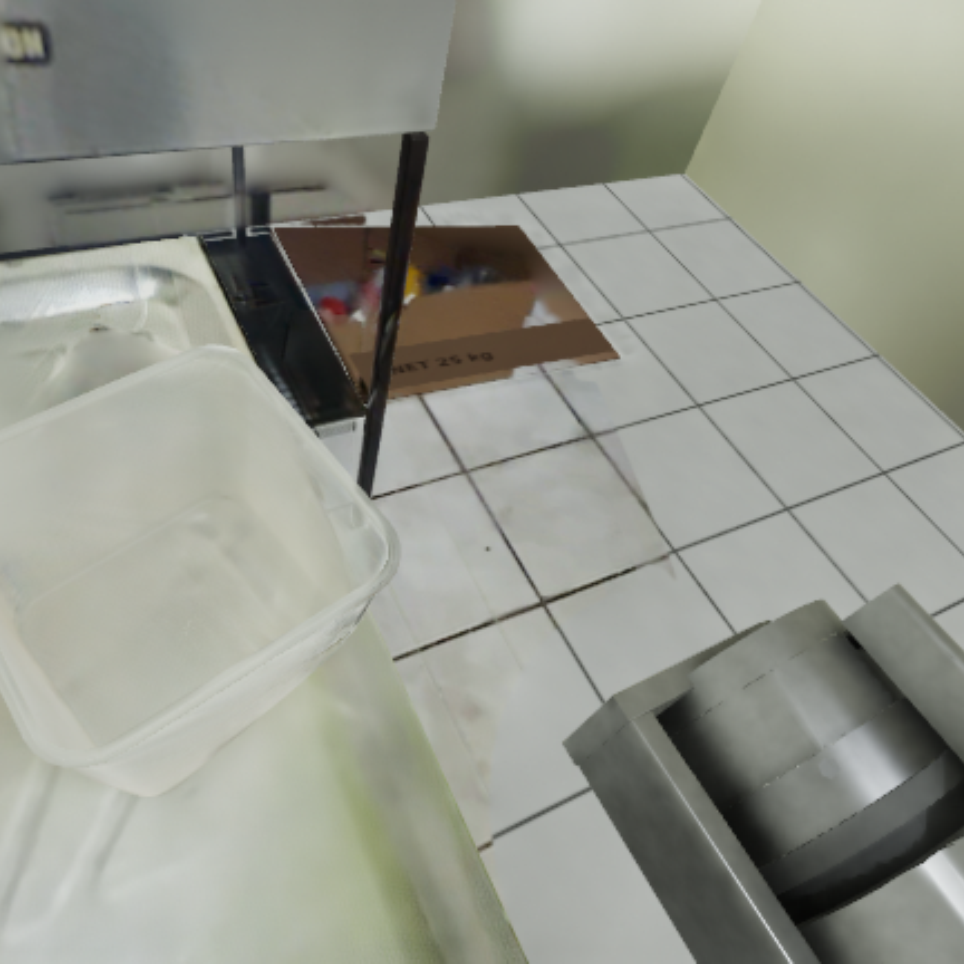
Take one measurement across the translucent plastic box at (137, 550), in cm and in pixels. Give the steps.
Physical size ≈ 14.2 cm
Endpoints: (26, 418), (270, 707)
Size in pixels = √((270 - 26)² + (707 - 418)²) = 378 px
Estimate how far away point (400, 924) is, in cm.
29.5
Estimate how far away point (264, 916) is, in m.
0.289
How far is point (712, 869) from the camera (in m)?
0.162
